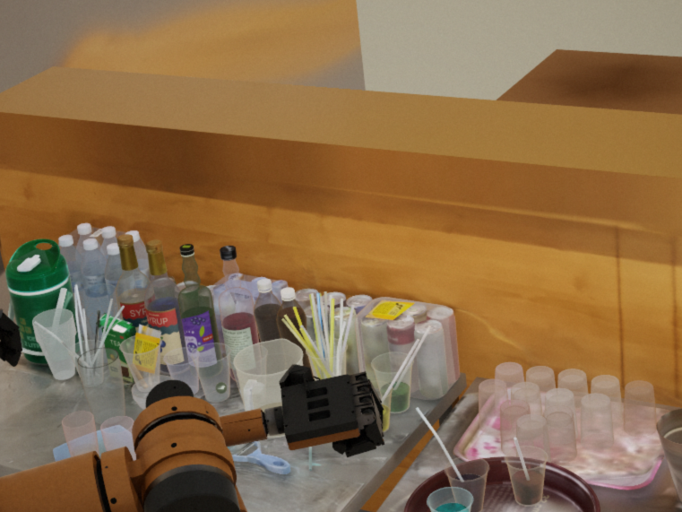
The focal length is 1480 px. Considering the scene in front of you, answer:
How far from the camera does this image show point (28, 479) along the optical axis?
6.307 ft

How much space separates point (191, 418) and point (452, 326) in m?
0.970

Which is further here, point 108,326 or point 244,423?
point 108,326

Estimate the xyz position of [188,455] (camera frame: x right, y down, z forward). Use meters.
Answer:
(-0.197, 0.259, 1.916)

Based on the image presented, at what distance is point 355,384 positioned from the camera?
2447 mm

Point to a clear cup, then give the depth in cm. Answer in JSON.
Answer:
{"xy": [98, 393], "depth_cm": 286.4}

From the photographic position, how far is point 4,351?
281.4cm

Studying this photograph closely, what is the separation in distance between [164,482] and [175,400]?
0.449ft

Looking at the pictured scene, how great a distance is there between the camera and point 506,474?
100.93 inches

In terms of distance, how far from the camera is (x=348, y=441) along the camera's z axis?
2.429 m

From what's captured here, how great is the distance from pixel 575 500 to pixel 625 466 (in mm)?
144

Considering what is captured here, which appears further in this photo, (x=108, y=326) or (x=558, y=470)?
(x=108, y=326)

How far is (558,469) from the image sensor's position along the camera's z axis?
2.517m

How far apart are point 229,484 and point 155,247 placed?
3.626 feet

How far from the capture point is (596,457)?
2.614 metres

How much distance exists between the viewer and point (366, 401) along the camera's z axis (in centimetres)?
240.5

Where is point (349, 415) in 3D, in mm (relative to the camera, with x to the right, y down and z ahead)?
(13, 257, 2383)

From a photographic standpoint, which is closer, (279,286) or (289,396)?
(289,396)
